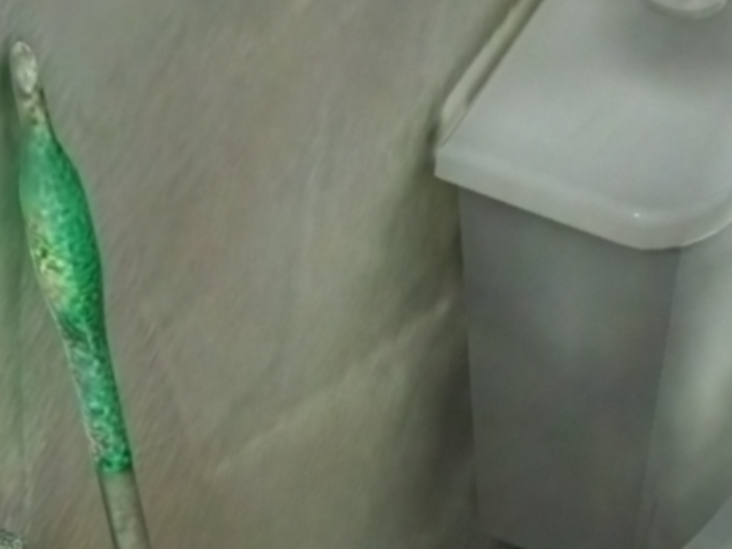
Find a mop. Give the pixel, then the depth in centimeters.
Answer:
(60, 214), 161.1 centimeters

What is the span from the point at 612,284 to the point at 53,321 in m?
0.564

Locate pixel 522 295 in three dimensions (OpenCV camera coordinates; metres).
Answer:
(0.098, 0.013, 2.267)

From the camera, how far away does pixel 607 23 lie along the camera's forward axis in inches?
89.05

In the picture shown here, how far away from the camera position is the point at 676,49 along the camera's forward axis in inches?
88.49

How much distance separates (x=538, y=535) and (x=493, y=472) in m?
0.062

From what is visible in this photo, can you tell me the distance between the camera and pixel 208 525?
2078 millimetres

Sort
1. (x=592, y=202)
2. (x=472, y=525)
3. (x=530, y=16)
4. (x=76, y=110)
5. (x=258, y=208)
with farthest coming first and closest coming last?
1. (x=472, y=525)
2. (x=530, y=16)
3. (x=592, y=202)
4. (x=258, y=208)
5. (x=76, y=110)

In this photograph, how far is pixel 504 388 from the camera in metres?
2.348

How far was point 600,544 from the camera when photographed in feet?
7.976

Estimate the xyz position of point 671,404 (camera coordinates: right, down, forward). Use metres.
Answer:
(0.197, 0.084, 2.318)

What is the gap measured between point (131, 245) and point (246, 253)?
176mm

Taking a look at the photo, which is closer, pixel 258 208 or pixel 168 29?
pixel 168 29

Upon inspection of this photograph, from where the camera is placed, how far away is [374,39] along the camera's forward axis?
80.42 inches

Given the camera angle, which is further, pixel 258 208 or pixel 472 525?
pixel 472 525

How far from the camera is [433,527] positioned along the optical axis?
255.7 cm

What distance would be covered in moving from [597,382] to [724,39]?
233mm

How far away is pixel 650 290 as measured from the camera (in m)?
2.215
